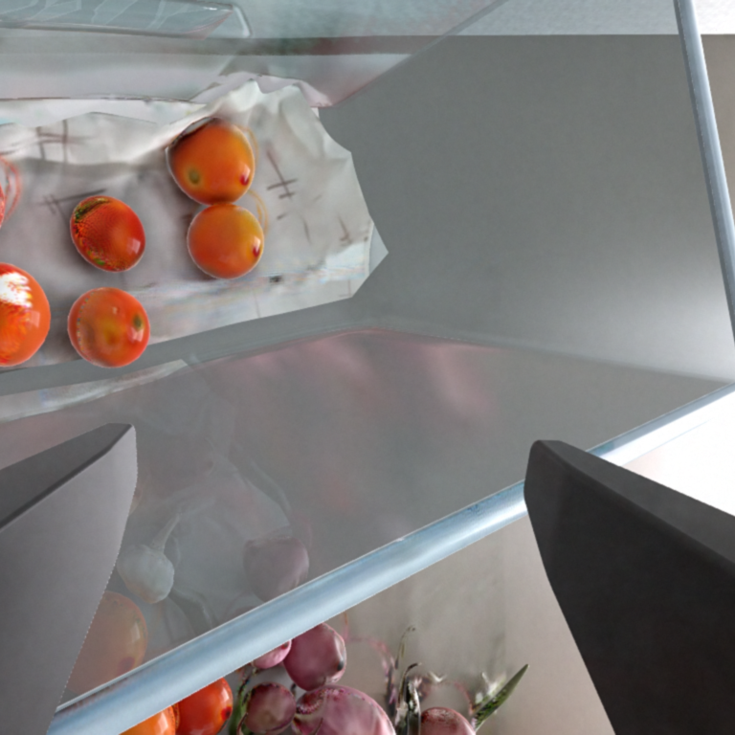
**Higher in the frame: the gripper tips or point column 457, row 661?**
the gripper tips

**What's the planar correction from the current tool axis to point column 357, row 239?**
right 38 mm, down 39 mm

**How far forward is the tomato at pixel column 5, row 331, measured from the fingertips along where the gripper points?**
~226 mm

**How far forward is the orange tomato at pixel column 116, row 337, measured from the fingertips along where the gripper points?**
~261 mm

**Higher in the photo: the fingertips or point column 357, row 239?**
point column 357, row 239

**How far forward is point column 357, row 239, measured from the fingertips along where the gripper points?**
~423 mm

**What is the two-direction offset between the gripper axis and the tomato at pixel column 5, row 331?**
left 152 mm, down 51 mm

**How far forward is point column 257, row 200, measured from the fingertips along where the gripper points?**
~405 mm

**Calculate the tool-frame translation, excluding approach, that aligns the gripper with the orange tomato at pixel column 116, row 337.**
left 106 mm, down 65 mm

